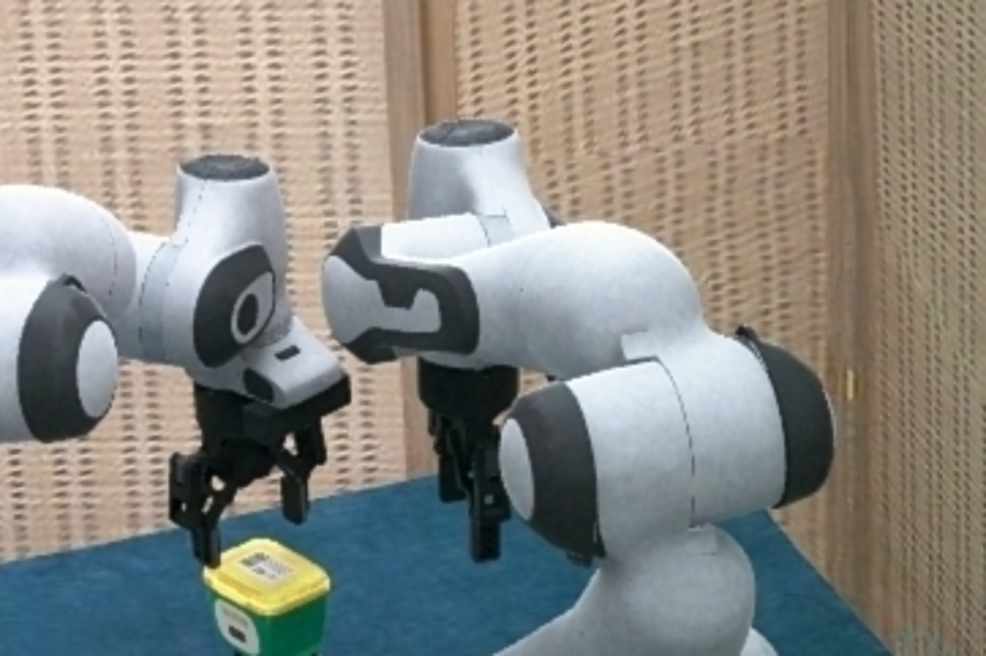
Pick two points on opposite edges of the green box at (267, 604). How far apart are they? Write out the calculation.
True size ≈ 9.4 cm
Opposite edges: (210, 604), (326, 604)
Size in pixels = 326 − 210 = 116 px
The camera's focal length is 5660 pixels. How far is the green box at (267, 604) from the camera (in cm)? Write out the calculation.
Distance = focal length × true size / size in pixels = 5660 × 9.4 / 116 = 458.7 cm
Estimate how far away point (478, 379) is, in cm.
415.3
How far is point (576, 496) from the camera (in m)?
3.630
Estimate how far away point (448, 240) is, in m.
4.018
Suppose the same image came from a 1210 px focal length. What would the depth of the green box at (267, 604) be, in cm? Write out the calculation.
Distance = focal length × true size / size in pixels = 1210 × 9.4 / 116 = 98.1 cm
